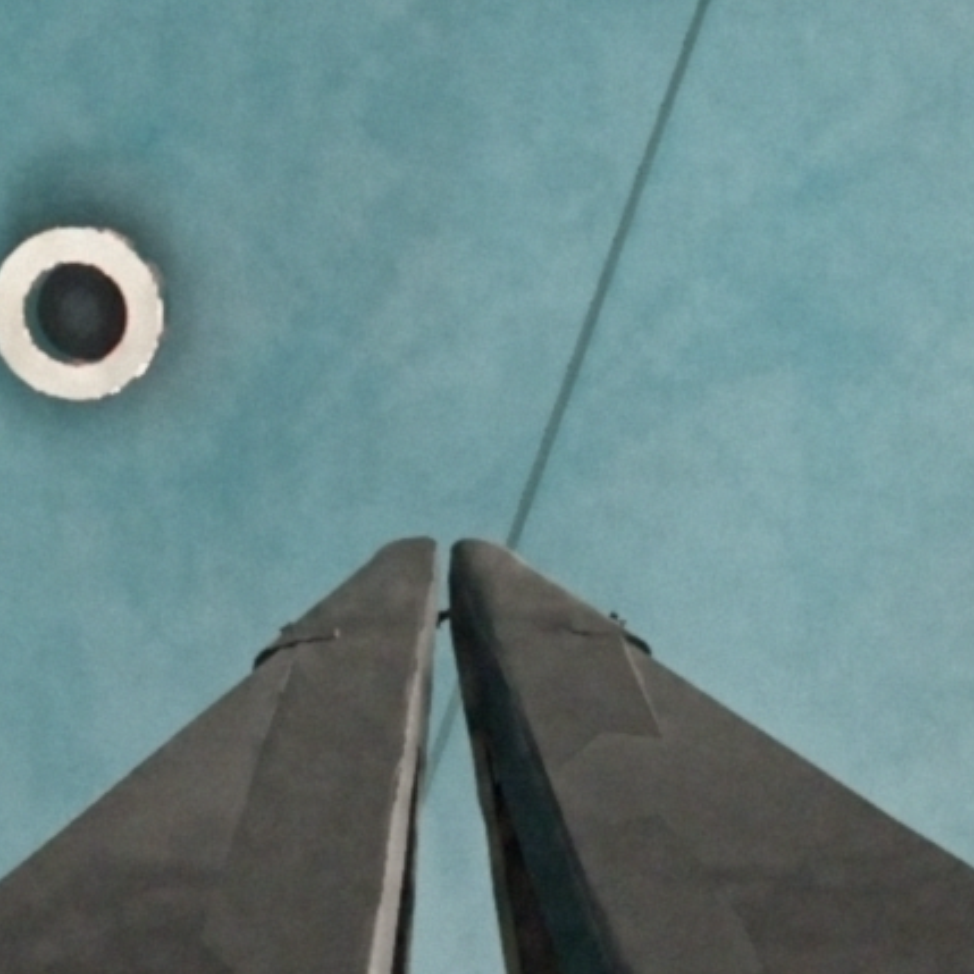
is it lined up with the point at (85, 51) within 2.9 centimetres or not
Nope
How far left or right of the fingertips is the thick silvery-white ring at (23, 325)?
5.9 centimetres left
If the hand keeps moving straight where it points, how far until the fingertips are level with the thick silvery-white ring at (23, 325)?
8.9 centimetres
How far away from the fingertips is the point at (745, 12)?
12.9 centimetres
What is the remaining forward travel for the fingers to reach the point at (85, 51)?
11.7 centimetres
